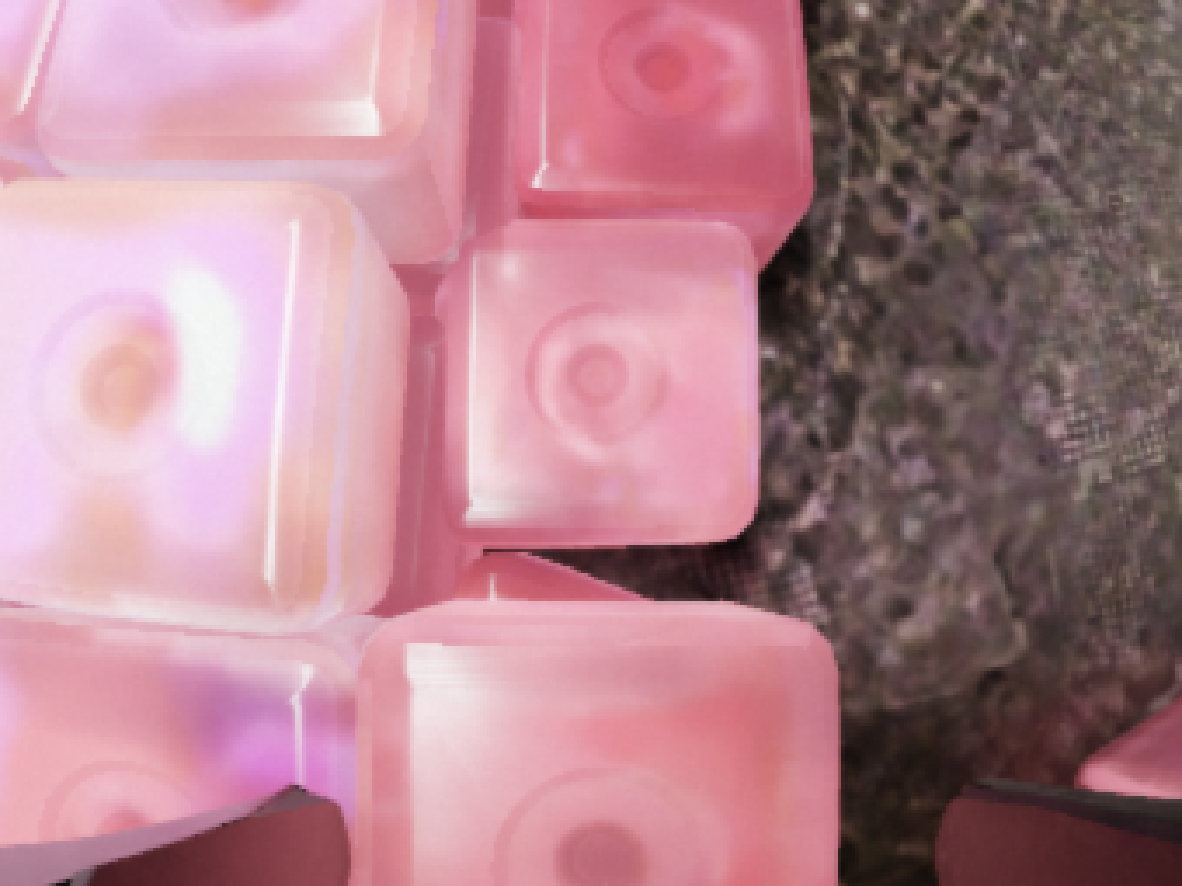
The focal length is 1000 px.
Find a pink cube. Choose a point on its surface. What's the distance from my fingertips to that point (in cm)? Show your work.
Where the fingertips would meet: at (643, 793), depth ~ 9.2 cm
Pink cube: at (564, 314), depth ~ 17.0 cm
Ahead = object depth - fingertip depth = 17.0 - 9.2 = 7.8 cm
Right of the fingertips ~ -0.9 cm
Down from the fingertips ~ -4.9 cm
Straight-line distance = sqrt(ahead**2 + right**2 + down**2) = sqrt(7.8**2 + (-0.9)**2 + (-4.9)**2) = 9.3 cm
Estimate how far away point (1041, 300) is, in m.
0.229
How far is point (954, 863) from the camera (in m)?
0.090
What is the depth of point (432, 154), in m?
0.130
